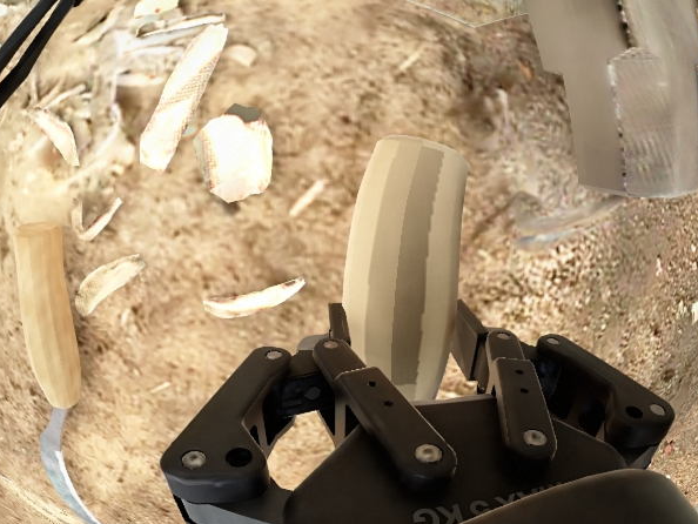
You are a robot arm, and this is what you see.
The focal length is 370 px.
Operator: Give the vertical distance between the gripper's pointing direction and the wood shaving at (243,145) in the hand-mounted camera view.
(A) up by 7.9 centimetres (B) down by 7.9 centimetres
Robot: (A) up by 7.9 centimetres
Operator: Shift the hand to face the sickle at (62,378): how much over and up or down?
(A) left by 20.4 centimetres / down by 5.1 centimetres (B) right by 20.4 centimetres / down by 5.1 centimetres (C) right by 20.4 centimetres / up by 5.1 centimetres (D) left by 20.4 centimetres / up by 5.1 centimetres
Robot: (A) left by 20.4 centimetres / down by 5.1 centimetres
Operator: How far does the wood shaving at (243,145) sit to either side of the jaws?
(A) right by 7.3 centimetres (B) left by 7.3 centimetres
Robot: (B) left by 7.3 centimetres
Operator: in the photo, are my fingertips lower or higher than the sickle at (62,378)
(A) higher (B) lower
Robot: (A) higher
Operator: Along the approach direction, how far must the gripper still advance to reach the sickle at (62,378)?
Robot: 1.1 centimetres.
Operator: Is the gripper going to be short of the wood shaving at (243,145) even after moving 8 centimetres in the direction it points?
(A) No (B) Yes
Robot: (A) No
